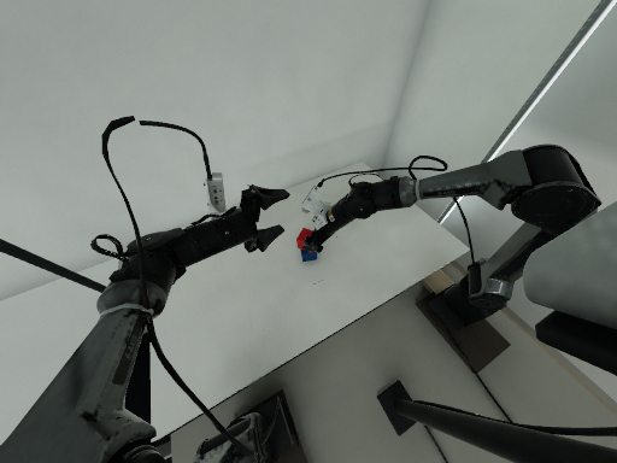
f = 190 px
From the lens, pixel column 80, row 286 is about 25.0 inches away.
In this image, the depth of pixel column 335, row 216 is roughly 17.7 inches.
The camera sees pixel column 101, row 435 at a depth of 4.2 inches.
